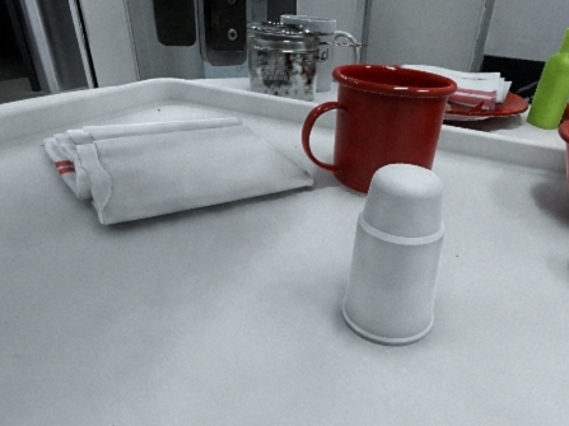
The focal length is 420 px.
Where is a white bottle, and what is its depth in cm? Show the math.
Position in the image: (382, 304)
Edges: (383, 345), (406, 164)
Size in the image = √((406 − 383)² + (345 − 164)²) = 182 px
Real size ≈ 7.8 cm
Depth = focal length × real size ÷ size in the image = 420 × 7.8 ÷ 182 = 18.0 cm
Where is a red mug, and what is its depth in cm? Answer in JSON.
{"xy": [409, 106], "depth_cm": 27.7}
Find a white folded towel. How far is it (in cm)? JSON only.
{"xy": [183, 154], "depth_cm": 33.2}
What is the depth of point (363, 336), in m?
0.185
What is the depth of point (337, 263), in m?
0.234
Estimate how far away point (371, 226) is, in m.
0.166
